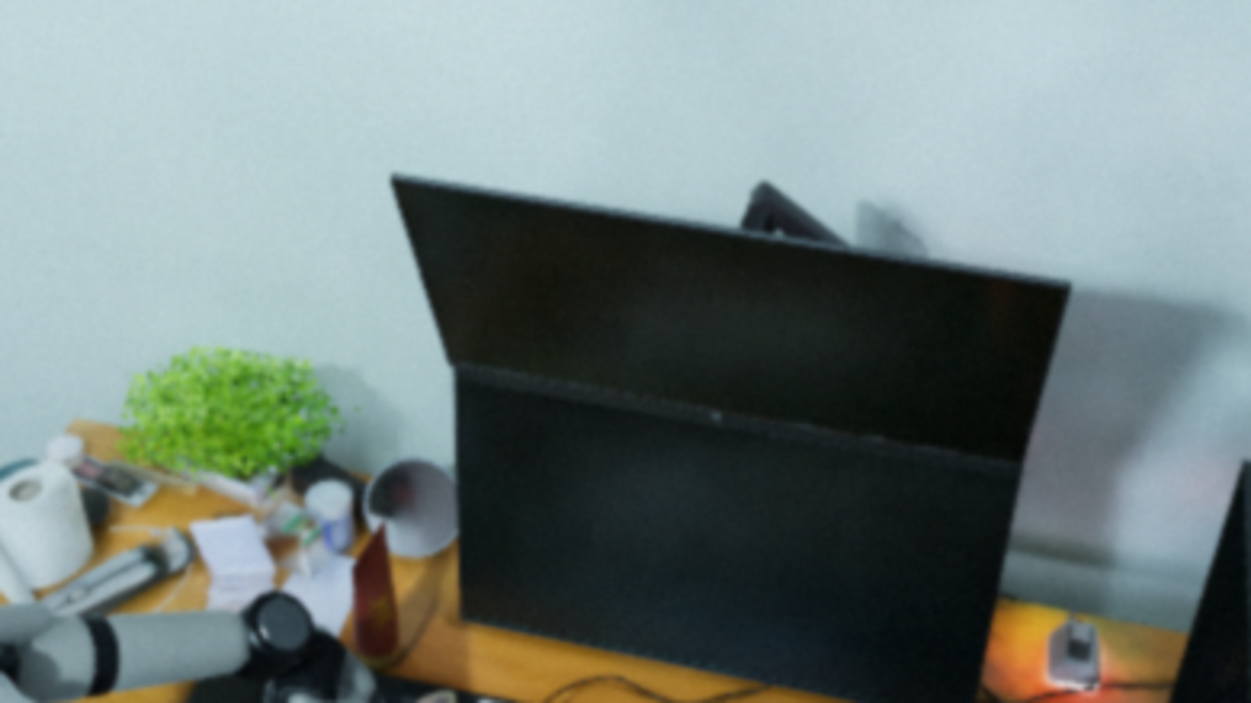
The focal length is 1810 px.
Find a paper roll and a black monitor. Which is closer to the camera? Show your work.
Paper roll: at (43, 502), depth ≈ 192.2 cm
Black monitor: at (710, 537), depth ≈ 173.5 cm
Compare the depths: 173.5 < 192.2
Closer to the camera: black monitor
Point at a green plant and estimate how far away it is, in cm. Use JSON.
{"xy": [229, 434], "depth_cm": 190.7}
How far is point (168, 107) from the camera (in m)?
1.930
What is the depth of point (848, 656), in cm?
177.1
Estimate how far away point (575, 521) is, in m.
1.770
